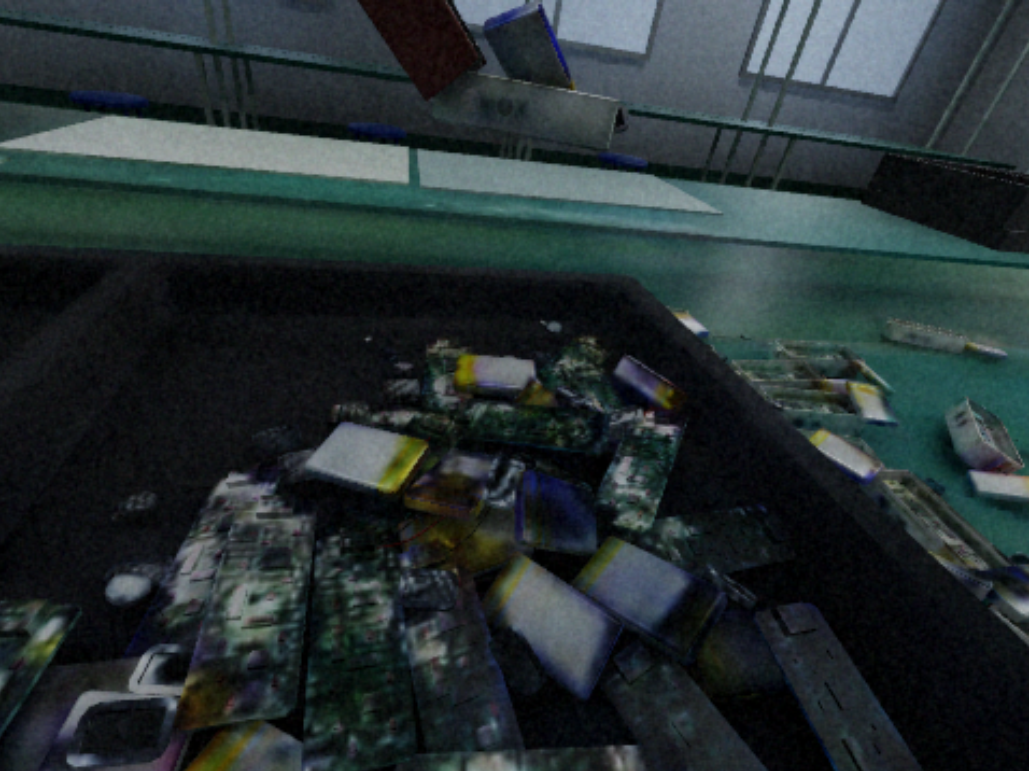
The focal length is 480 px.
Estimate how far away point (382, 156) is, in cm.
73.3
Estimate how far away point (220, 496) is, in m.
0.13
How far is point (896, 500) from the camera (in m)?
0.22
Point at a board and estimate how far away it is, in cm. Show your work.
Position in the image: (547, 427)
Endpoints: (467, 398), (607, 439)
Span in the image = √((607 - 467)² + (439 - 398)²) = 146 px
True span ≈ 4.9 cm
Depth = focal length · true span / span in the image = 480 · 4.9 / 146 = 16.1 cm
